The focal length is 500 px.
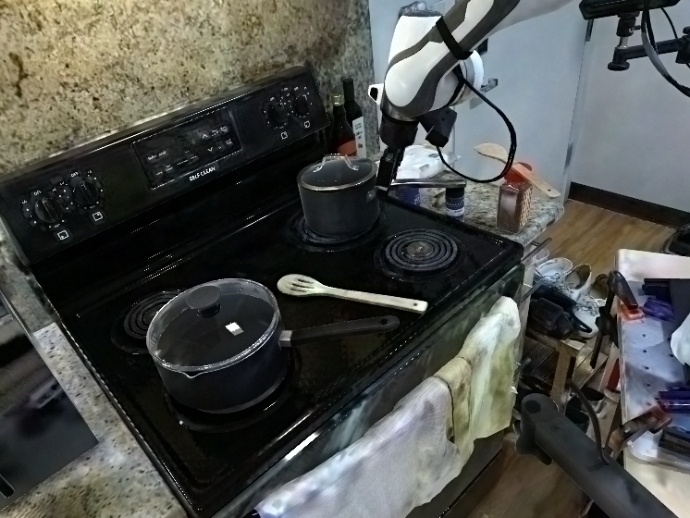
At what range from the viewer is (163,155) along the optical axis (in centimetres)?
101.6

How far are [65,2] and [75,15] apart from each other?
0.024m

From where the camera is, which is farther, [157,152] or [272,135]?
[272,135]

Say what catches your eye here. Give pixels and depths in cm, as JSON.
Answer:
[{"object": "grey pot", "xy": [353, 214], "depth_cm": 106.2}, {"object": "slotted wooden spoon", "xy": [401, 302], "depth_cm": 90.0}]

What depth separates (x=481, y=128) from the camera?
77.16 inches

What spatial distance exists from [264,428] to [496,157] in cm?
77.6

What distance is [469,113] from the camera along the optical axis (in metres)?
1.869

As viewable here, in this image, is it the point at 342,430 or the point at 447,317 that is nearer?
the point at 342,430

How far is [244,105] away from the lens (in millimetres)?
1115

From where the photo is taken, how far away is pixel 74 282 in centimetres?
100.5

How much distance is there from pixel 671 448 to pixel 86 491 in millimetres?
864

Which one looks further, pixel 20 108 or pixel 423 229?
pixel 423 229

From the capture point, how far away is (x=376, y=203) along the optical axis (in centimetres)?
110.8

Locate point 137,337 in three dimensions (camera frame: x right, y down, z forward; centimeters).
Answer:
(-38.2, 14.4, 89.5)

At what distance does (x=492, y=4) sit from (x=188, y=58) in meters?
0.679

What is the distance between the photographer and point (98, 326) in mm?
955

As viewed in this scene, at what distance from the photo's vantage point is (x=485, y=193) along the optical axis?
130.8cm

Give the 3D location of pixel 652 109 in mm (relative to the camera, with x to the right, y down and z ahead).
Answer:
(1395, -677, 2331)
